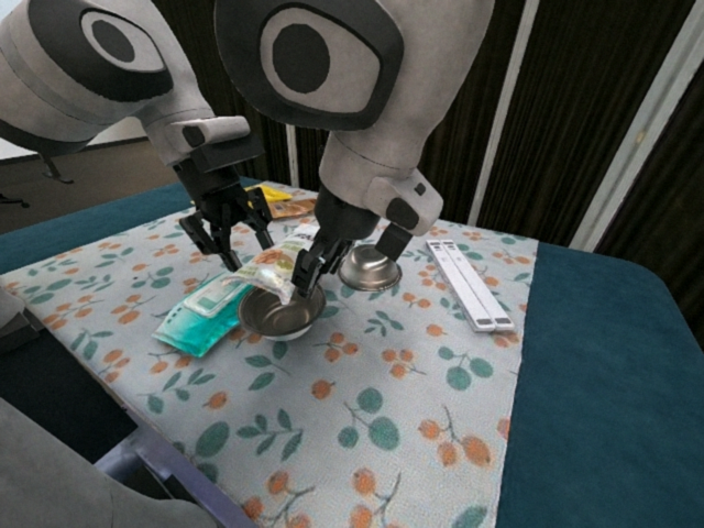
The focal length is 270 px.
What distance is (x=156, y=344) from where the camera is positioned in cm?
40.3

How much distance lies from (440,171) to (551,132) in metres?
0.347

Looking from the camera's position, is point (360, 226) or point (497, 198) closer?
point (360, 226)

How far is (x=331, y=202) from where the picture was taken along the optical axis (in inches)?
10.68

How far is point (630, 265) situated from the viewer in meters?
0.580

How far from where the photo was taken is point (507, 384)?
354mm

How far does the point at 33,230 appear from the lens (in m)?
0.696

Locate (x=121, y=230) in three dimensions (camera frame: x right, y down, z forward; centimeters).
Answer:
(-59.1, -8.6, 69.8)

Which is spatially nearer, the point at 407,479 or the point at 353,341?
the point at 407,479

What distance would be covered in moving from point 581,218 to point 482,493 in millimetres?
705

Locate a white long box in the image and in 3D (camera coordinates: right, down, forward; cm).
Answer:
[447,263], at (19.3, -0.1, 55.1)

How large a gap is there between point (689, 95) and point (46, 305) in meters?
1.184

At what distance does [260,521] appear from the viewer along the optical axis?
0.803 ft

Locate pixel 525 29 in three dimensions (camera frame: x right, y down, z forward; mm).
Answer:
(515, -698, 808)

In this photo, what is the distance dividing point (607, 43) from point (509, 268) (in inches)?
21.88

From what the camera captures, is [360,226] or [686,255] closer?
[360,226]

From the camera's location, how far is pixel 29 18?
0.213m

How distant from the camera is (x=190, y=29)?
1070mm
